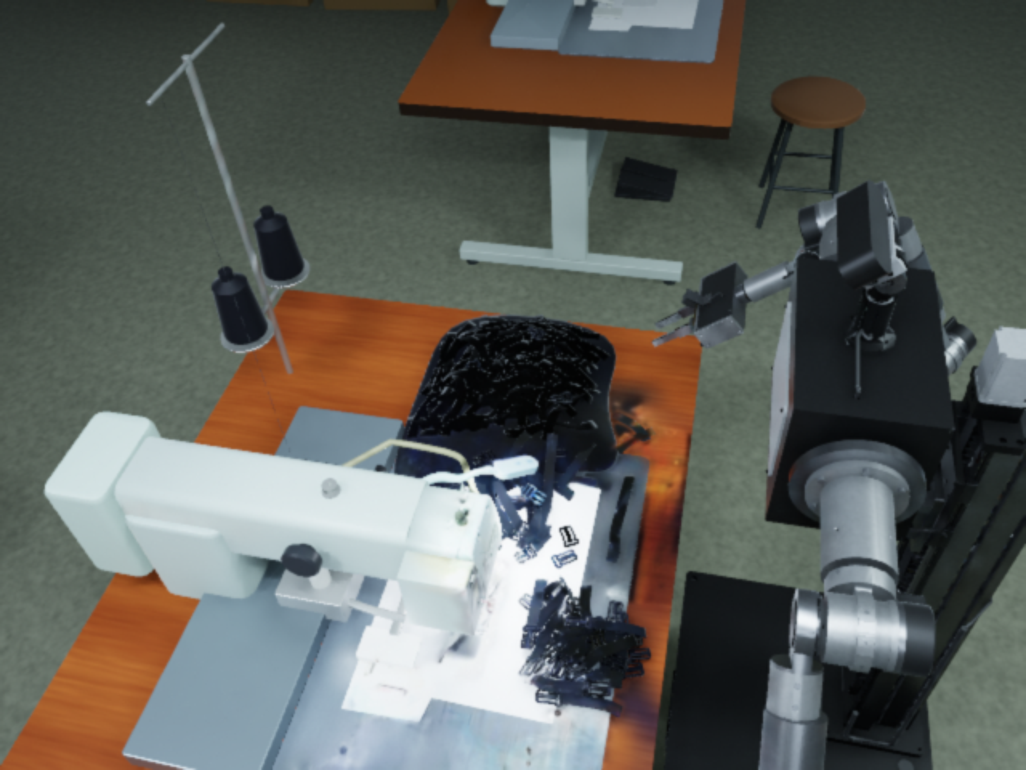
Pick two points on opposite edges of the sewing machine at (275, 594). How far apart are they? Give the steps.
True size ≈ 44.5 cm
Opposite edges: (271, 455), (280, 744)
Size in the image = √((280 - 271)² + (744 - 455)²) = 289 px
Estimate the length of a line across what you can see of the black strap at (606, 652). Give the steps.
True size ≈ 13.2 cm
Opposite edges: (566, 676), (634, 636)
Size in the image = √((634 - 566)² + (676 - 636)²) = 79 px
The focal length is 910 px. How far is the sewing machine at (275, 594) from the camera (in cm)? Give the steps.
Distance = focal length · true size / size in the image = 910 · 44.5 / 289 = 140.1 cm
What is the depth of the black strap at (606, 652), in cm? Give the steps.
Distance = focal length · true size / size in the image = 910 · 13.2 / 79 = 152.1 cm
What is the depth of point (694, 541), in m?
2.521
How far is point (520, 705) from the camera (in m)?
1.440
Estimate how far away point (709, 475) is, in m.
2.673
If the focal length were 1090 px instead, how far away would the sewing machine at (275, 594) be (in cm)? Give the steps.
Distance = focal length · true size / size in the image = 1090 · 44.5 / 289 = 167.8 cm
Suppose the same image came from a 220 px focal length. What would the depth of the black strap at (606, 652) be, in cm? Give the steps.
Distance = focal length · true size / size in the image = 220 · 13.2 / 79 = 36.8 cm
